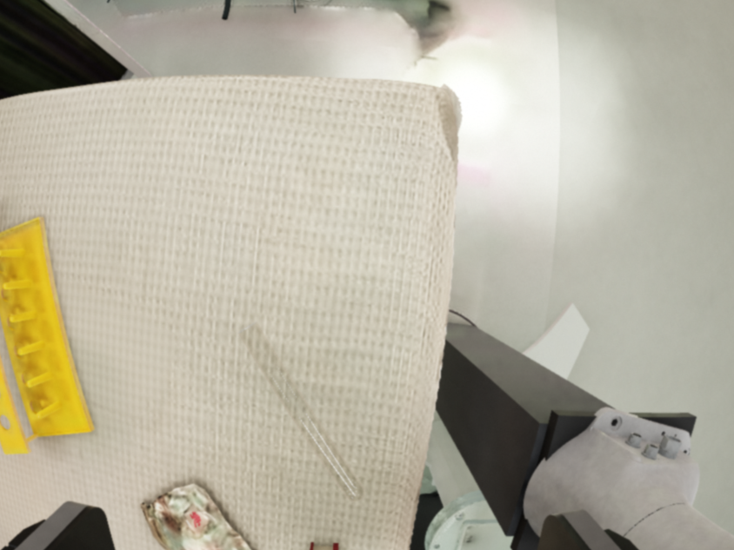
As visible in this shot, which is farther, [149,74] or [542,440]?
[149,74]

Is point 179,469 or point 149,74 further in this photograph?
point 149,74

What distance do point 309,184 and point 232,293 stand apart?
120 mm

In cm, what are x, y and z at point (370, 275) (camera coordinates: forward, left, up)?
(39.6, -0.3, 0.0)

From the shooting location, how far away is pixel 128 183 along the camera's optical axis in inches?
15.02

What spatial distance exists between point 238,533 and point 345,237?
329 millimetres

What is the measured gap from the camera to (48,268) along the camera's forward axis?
374 mm

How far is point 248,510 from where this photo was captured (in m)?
0.40

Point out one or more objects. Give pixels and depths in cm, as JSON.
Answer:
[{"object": "clear test tube", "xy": [259, 351], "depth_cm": 37.5}, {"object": "yellow test tube rack", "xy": [28, 342], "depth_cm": 37.7}]

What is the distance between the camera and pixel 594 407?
485 mm

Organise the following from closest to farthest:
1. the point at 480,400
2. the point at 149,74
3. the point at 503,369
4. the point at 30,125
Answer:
the point at 30,125, the point at 480,400, the point at 503,369, the point at 149,74

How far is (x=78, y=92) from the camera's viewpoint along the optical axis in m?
0.37

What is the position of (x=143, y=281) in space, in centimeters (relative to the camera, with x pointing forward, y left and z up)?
(38.7, 21.2, -0.7)

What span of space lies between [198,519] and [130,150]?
37.7 cm

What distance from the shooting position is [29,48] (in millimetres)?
633

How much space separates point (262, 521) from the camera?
40.3cm

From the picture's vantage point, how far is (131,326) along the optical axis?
38.8 centimetres

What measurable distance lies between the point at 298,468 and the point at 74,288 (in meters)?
0.29
